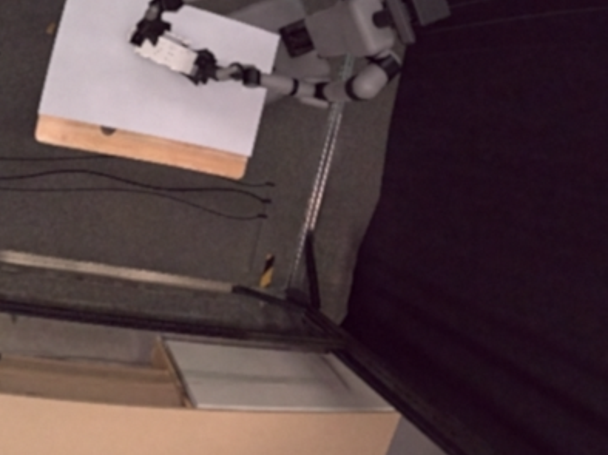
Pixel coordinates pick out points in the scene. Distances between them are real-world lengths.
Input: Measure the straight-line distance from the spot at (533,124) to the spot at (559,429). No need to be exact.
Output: approximately 4 ft
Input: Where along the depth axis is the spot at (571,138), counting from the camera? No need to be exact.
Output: approximately 6 ft
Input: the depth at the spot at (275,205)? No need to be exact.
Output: approximately 9 ft
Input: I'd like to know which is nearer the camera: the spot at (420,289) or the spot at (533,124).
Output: the spot at (533,124)
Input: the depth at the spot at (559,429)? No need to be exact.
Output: approximately 5 ft
